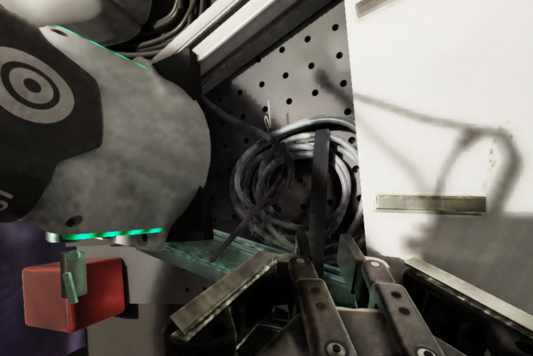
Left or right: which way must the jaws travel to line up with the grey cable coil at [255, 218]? Left for the grey cable coil at [255, 218].
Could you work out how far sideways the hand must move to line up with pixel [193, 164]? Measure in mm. Something like 102 mm left.
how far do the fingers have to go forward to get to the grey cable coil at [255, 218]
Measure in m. Roughly 0.07 m ahead of the tips.
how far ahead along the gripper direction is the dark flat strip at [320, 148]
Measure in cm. Something like 5 cm.
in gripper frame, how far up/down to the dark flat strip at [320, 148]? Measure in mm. You'd move 61 mm up.
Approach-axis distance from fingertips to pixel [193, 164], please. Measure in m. It's 0.05 m.
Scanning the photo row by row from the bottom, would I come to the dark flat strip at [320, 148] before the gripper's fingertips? No.
